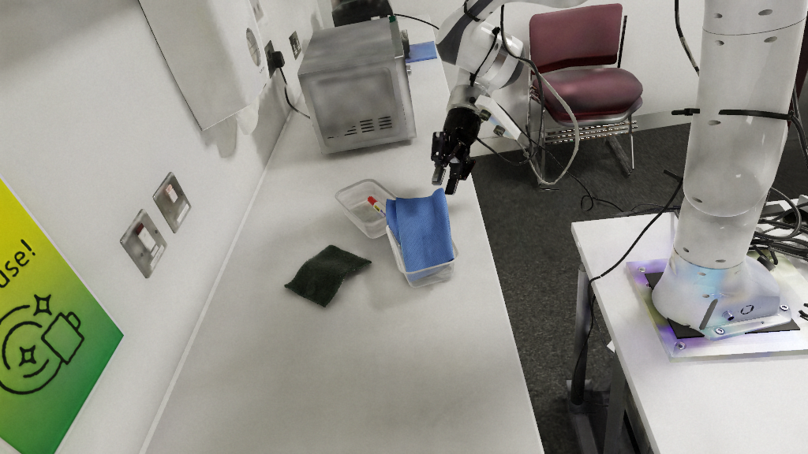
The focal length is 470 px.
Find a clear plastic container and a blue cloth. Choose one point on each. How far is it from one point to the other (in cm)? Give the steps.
Clear plastic container: pixel (442, 272), depth ≈ 86.7 cm
Blue cloth: pixel (417, 236), depth ≈ 95.0 cm
Gap in the image plane ≈ 7.6 cm
Depth gap = 95.0 − 86.7 = 8.3 cm
Total distance = √(gap in the image plane² + depth gap²) = √(7.6² + 8.3²) = 11.3 cm
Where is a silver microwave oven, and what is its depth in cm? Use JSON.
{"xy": [377, 96], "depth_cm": 126.6}
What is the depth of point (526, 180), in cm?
274.4
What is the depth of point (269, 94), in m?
1.52
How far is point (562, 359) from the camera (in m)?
1.75
